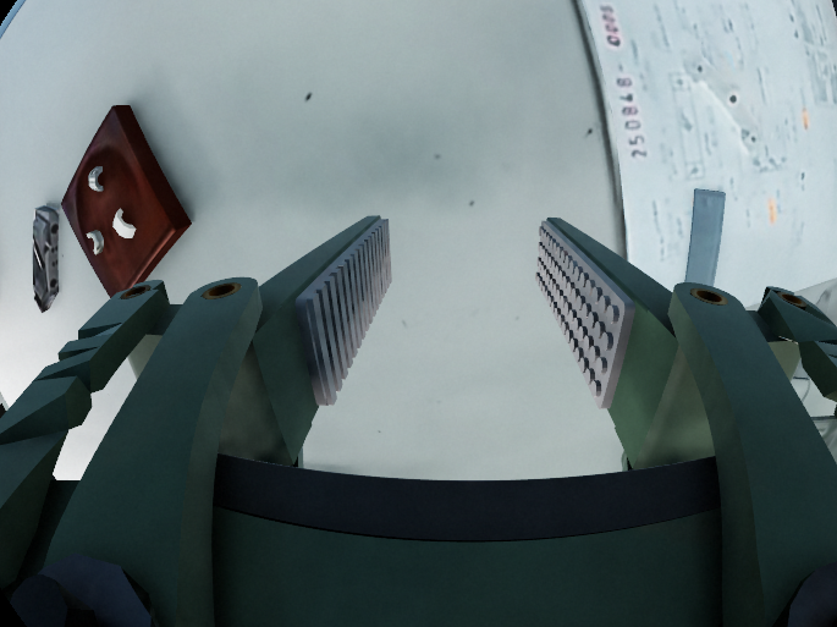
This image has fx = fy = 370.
Tell me the sideways offset of the brown wooden block near (137, 177) relative to the end effector.
[1] 19 centimeters left
[2] 19 centimeters right

1

Where does the flat blue-grey plate near (708, 238) sit laterally compared with the fingertips?
[1] 14 centimeters left
[2] 14 centimeters right

2

State the gripper-frame displacement from the fingertips to the surface at (108, 210).
[1] 23 centimeters left / 2 centimeters up / 5 centimeters forward
[2] 23 centimeters left / 2 centimeters down / 5 centimeters forward
[3] 23 centimeters right / 2 centimeters up / 5 centimeters forward
[4] 23 centimeters right / 2 centimeters down / 5 centimeters forward

1

How far is the surface at (716, 198) laterally from where the fingertips are?
[1] 14 centimeters left
[2] 14 centimeters right

2

Is the surface at (701, 78) to your left, gripper-wise?
[1] Yes
[2] No

2

